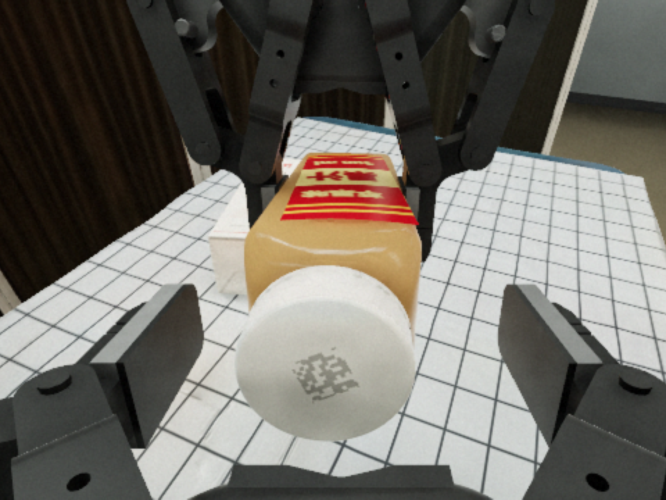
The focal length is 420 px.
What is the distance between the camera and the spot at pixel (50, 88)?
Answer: It's 85.8 centimeters away.
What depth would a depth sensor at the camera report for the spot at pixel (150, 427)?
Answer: Maybe 9.3 centimeters.
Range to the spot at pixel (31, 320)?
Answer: About 47.8 centimeters from the camera.
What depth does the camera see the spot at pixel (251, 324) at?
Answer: 9.1 centimeters.
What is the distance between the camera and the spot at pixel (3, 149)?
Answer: The camera is 90.1 centimeters from the spot at pixel (3, 149).
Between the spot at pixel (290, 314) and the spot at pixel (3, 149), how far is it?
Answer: Just about 107.0 centimeters.
